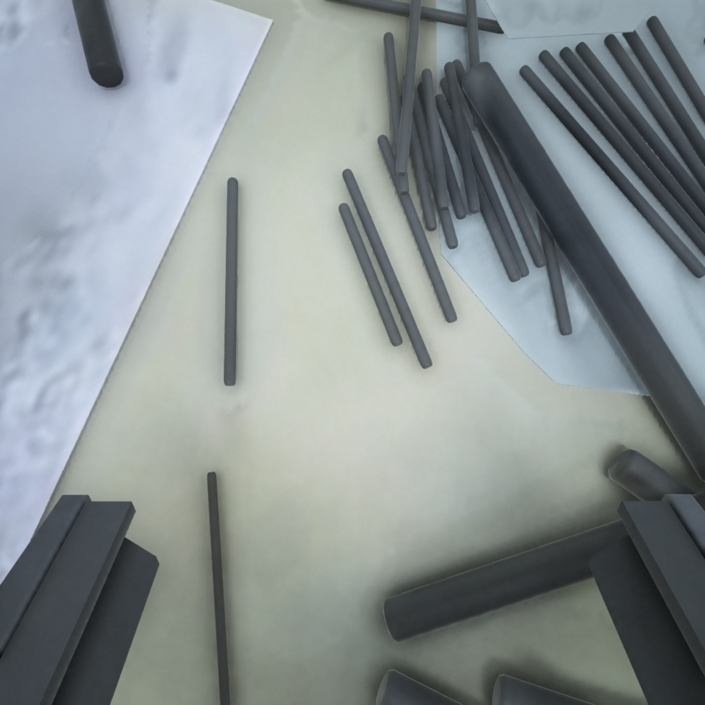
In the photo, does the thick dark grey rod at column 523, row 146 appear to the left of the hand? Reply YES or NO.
NO
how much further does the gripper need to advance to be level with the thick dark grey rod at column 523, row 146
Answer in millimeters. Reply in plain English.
Looking down the gripper's axis, the fingertips are behind the thick dark grey rod at column 523, row 146 by 92 mm.
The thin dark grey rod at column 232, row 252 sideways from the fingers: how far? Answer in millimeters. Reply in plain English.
Laterally, the thin dark grey rod at column 232, row 252 lies away from the gripper tips by 43 mm to the left.
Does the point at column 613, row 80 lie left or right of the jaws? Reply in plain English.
The lateral correction needed for the point at column 613, row 80 is to the right.
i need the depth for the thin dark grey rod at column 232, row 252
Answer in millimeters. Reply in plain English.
The distance between the lens and the thin dark grey rod at column 232, row 252 is 153 mm.
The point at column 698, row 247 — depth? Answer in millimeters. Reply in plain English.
The point at column 698, row 247 appears at a camera distance of 153 mm.
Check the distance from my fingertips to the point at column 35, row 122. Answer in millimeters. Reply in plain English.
Measured from the fingertips, the point at column 35, row 122 is 172 mm away.
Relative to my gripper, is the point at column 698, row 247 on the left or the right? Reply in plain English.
Relative to my fingers, the point at column 698, row 247 is on my right.
